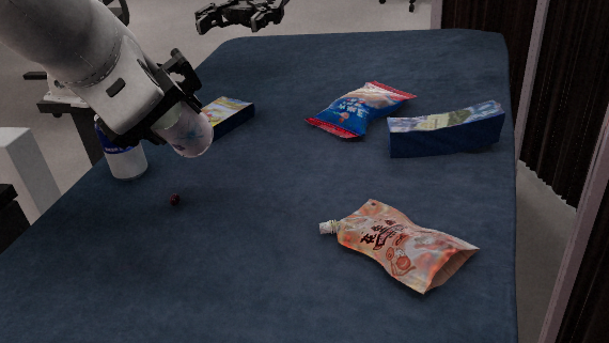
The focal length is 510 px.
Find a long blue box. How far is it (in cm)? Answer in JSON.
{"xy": [444, 136], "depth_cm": 81.6}
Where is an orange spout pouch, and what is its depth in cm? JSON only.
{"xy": [393, 237], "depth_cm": 65.1}
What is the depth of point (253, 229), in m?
0.747
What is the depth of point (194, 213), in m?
0.800
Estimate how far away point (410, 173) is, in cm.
80.8
